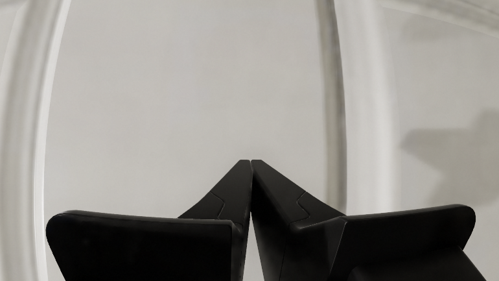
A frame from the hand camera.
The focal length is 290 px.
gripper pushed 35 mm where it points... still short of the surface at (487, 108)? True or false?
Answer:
true
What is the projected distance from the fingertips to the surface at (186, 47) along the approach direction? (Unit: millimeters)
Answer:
about 80 mm
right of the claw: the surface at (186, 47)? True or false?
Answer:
false
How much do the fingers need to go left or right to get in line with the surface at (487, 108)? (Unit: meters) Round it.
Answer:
right by 0.20 m
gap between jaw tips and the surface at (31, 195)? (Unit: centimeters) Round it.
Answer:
about 16 cm
